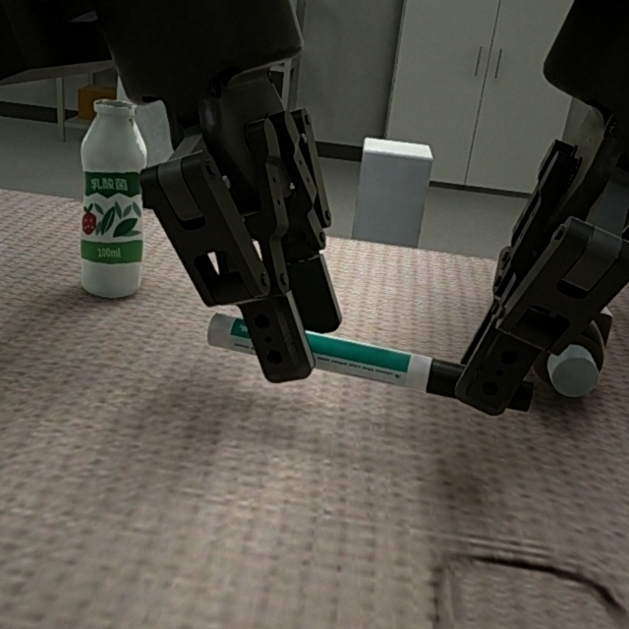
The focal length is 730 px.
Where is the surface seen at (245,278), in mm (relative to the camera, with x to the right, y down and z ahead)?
(-25, -13, 267)

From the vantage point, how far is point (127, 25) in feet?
0.866

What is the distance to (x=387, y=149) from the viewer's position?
0.841 meters

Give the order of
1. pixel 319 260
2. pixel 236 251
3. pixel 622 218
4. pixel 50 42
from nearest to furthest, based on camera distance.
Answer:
pixel 622 218 → pixel 236 251 → pixel 50 42 → pixel 319 260

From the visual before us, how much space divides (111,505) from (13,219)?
1.179 feet

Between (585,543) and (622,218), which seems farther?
(585,543)

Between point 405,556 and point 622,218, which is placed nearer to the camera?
point 622,218

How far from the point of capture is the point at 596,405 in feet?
1.295

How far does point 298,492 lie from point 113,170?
0.224m

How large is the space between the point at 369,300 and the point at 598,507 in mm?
223

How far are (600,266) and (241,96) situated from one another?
0.152 m

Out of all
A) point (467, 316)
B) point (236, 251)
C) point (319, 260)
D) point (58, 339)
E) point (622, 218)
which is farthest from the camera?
point (467, 316)

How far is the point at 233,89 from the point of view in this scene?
0.282 m

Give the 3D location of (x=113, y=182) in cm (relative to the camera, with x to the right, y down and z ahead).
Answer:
(-11.6, -7.6, 42.2)

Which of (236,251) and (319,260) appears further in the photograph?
(319,260)

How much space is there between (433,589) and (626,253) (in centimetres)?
13.2

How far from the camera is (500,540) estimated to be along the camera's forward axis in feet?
0.937

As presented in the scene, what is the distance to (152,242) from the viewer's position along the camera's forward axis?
55.5 cm

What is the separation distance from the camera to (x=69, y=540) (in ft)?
0.855

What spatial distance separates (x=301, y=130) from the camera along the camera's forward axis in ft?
1.157

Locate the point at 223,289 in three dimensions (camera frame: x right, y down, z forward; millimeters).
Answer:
(-34, -9, 273)

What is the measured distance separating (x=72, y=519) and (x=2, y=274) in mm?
249

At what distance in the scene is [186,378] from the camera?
37.3 centimetres
